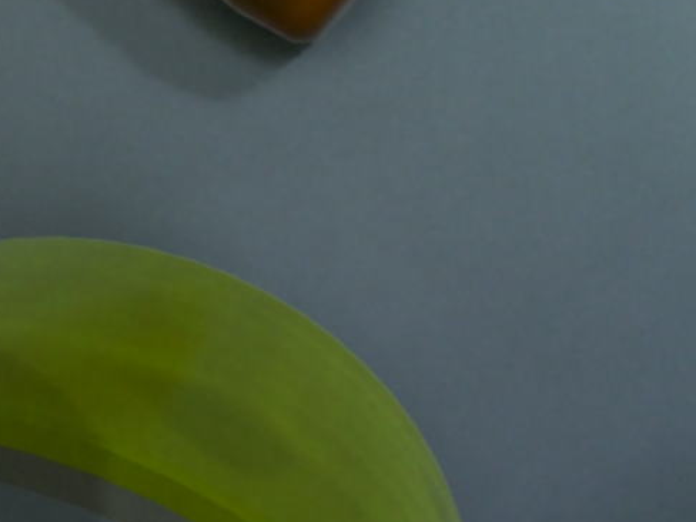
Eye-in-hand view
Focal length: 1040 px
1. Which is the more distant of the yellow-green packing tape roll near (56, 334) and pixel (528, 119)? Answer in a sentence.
I'd go with pixel (528, 119).
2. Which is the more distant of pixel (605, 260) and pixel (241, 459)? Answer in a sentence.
I'd go with pixel (605, 260).
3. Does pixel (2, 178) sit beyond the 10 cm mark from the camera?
yes
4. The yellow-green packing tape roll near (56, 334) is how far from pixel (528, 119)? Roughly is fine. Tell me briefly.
Around 10 cm.
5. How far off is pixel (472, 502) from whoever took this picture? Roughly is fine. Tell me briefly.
Maybe 17 cm.
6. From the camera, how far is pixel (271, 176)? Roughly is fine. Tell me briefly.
Roughly 16 cm.
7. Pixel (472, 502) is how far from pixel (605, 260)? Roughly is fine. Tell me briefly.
Just about 5 cm.
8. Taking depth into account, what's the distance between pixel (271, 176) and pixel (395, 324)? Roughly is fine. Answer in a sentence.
My estimate is 3 cm.
